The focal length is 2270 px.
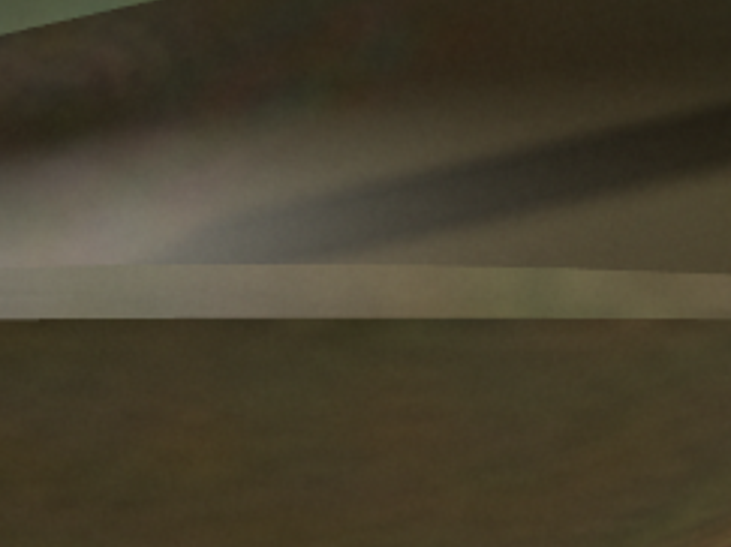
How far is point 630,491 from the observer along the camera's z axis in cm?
10.0

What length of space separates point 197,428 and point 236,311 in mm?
11

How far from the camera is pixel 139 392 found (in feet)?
0.286

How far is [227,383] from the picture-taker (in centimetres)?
8.7

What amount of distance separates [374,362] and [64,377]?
0.46 inches

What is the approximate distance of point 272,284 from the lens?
8.2cm

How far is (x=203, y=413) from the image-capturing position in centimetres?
8.9

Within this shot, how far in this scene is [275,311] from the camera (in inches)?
3.20

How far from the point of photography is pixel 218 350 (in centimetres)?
8.4

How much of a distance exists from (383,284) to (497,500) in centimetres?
2.1

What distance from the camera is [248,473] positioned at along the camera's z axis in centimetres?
9.6

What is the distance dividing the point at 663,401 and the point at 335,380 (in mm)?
13

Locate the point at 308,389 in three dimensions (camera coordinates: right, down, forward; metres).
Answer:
(-0.002, 0.004, 0.087)

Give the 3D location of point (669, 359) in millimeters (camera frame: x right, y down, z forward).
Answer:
(11, 3, 86)

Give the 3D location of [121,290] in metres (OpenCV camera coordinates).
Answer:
(-0.009, 0.001, 0.081)

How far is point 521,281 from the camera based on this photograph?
82 millimetres

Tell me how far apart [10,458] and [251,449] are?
1.0 cm
